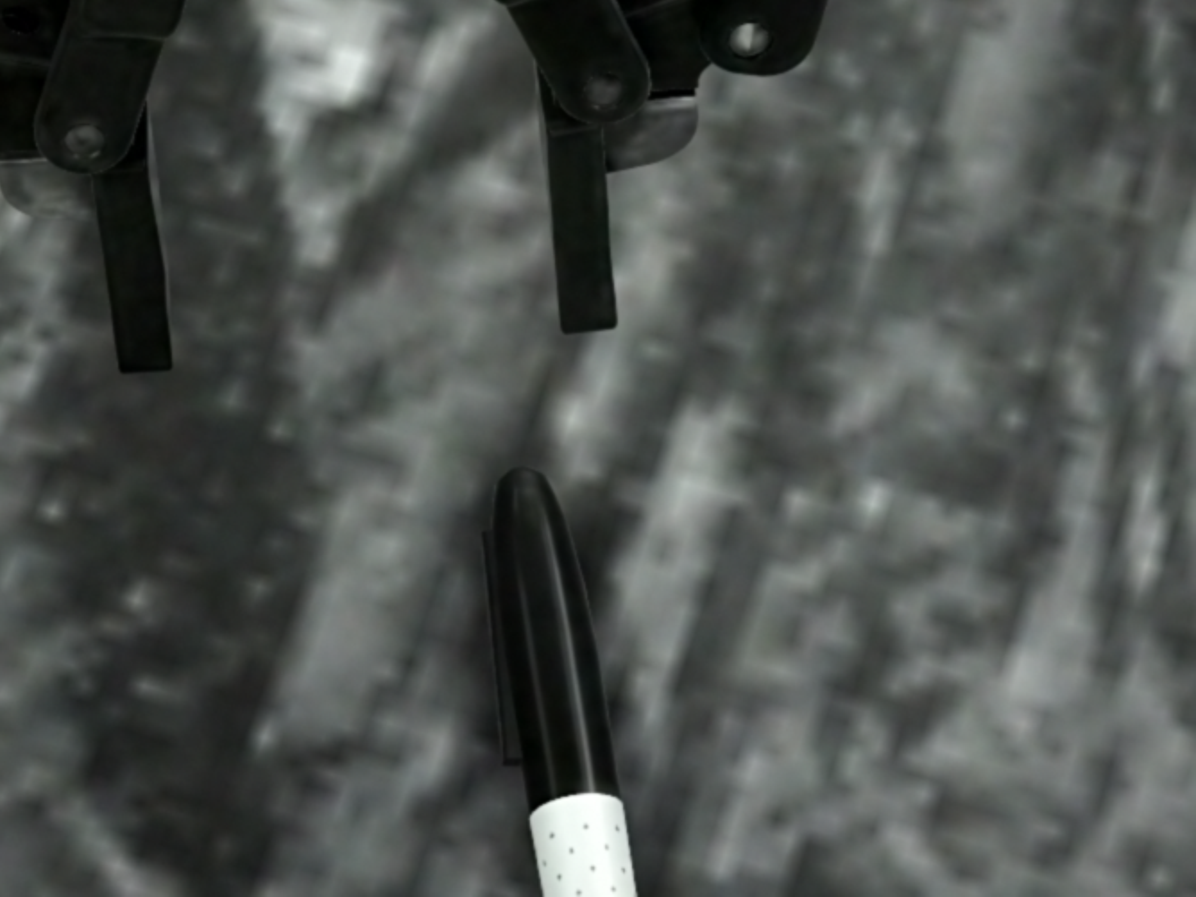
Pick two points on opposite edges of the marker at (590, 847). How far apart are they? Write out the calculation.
Actual span ≈ 1.2 cm
Opposite edges: (537, 856), (628, 842)
Apparent span = √((628 - 537)² + (856 - 842)²) = 92 px
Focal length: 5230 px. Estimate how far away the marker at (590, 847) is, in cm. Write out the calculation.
Depth = focal length · actual span / apparent span = 5230 · 1.2 / 92 = 68.2 cm
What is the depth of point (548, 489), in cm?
69.6
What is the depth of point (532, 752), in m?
0.677
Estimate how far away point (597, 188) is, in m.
0.644
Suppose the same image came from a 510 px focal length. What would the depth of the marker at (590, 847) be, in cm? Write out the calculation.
Depth = focal length · actual span / apparent span = 510 · 1.2 / 92 = 6.7 cm
